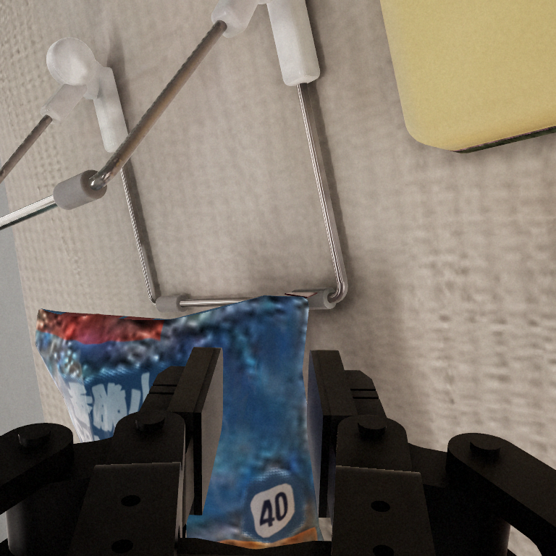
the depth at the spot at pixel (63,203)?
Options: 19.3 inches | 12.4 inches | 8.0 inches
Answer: 8.0 inches
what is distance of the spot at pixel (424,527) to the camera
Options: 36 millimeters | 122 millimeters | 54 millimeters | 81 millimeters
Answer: 81 millimeters
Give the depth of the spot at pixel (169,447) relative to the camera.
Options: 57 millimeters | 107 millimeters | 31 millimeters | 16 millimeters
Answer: 107 millimeters
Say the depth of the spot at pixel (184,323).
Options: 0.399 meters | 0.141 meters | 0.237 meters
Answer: 0.237 meters
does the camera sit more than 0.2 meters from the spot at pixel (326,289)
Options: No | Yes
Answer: Yes
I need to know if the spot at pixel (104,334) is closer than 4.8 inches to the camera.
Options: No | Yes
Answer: No
